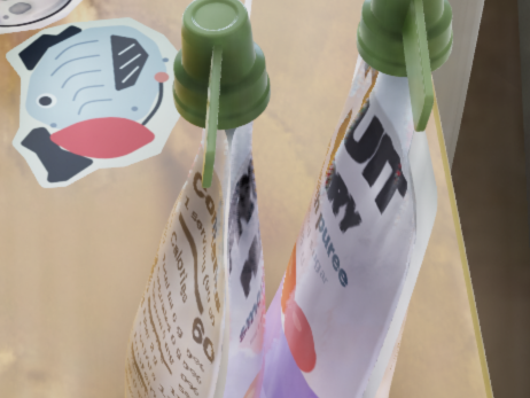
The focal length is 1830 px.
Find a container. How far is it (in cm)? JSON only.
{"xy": [194, 273], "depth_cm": 35.1}
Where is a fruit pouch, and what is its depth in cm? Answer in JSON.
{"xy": [380, 204], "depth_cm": 35.1}
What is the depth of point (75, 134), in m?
0.479
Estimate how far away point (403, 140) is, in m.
0.343
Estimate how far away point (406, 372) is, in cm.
43.2
